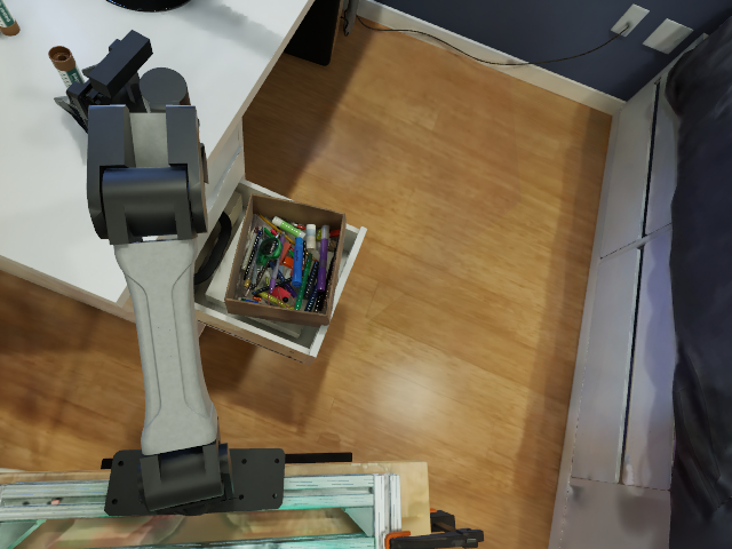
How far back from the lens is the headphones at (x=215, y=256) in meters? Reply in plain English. The headphones at (x=215, y=256) lies at roughly 0.997 m from the camera.
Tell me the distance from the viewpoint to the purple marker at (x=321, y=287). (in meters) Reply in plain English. In camera coordinates, the purple marker at (x=321, y=287) has a depth of 0.948 m.
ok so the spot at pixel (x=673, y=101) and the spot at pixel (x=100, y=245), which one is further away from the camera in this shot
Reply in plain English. In terms of distance to the camera, between the spot at pixel (x=673, y=101) and the spot at pixel (x=100, y=245) the larger belongs to the spot at pixel (x=673, y=101).
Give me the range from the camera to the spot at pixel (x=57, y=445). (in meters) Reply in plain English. The spot at pixel (x=57, y=445) sits 1.170 m from the camera.
